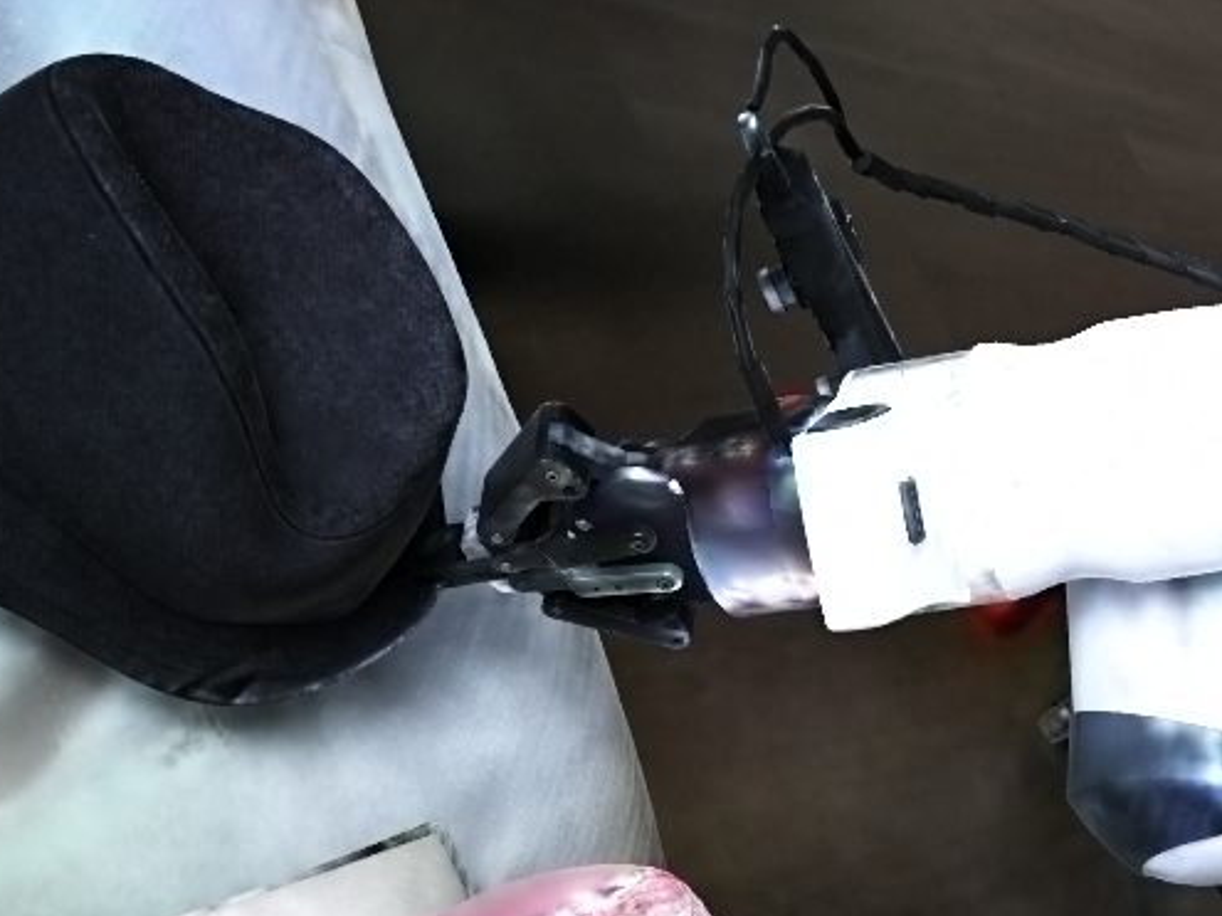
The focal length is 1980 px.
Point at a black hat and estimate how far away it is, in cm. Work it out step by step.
Position in the image: (223, 448)
Opposite edges: (117, 54), (117, 670)
Size in pixels = 670 − 54 = 616 px
True size ≈ 19.9 cm
Distance = focal length × true size / size in pixels = 1980 × 19.9 / 616 = 64.0 cm
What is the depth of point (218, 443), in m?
0.635
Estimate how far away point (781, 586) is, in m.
0.686
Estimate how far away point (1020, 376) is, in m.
0.646
